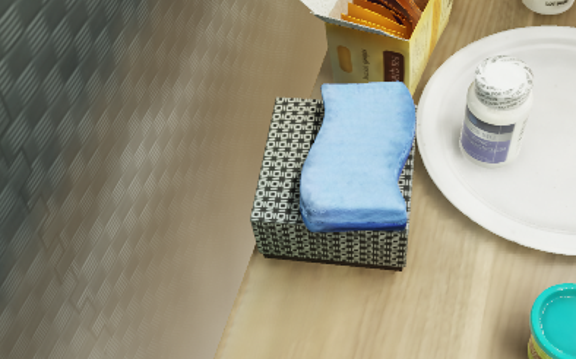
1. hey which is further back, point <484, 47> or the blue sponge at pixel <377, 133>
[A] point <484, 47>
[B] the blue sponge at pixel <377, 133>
A
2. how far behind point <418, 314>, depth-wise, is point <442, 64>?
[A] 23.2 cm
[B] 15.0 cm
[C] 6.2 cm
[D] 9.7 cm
D
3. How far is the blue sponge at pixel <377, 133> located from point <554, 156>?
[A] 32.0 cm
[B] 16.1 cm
B
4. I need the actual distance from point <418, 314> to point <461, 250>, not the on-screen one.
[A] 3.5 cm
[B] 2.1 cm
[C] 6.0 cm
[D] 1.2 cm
C
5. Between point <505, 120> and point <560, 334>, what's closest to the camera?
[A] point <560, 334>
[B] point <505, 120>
A
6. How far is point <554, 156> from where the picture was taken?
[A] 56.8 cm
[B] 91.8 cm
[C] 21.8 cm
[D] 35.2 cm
A
